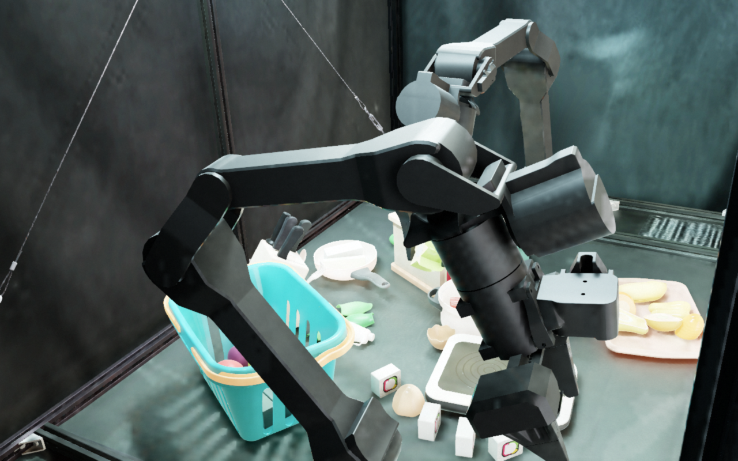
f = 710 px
Distance from camera to the toy food located at (x=636, y=322): does it exceed 180cm? -> no
Distance from camera to the small white block located at (x=426, y=431): does it exceed 50cm? -> yes
Distance from camera to the spot at (x=497, y=202): does it exceed 62cm? -> no
